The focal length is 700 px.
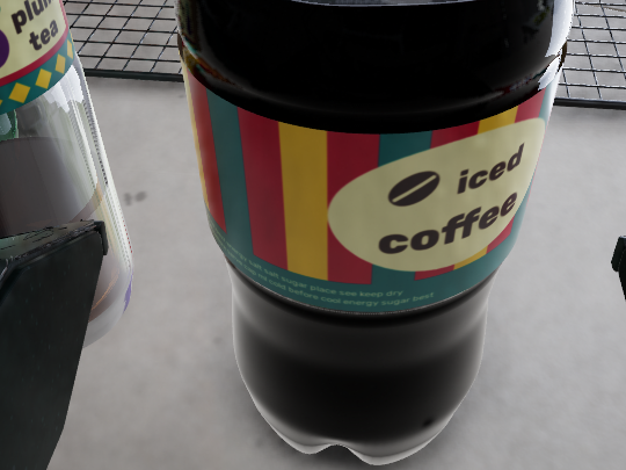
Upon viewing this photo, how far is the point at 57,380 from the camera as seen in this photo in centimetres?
9.2

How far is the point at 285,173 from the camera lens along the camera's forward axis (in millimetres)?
104

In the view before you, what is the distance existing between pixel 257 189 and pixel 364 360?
1.74 inches

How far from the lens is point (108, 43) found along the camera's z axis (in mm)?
325

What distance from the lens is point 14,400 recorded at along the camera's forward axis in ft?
0.261

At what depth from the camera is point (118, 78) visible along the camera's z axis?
1.003 feet

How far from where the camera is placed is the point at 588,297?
0.701ft

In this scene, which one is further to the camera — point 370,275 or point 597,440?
point 597,440

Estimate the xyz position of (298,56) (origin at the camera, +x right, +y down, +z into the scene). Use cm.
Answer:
(-0.2, -2.3, 9.1)

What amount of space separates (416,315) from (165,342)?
0.101 meters

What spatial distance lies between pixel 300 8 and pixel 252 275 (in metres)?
0.053

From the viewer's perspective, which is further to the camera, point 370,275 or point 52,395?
point 370,275

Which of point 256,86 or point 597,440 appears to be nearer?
point 256,86

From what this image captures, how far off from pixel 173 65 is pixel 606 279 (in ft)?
0.678

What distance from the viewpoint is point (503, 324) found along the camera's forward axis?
0.207m

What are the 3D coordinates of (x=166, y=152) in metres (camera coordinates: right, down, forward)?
(-0.057, -0.032, 0.272)

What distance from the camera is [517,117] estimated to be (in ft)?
0.335
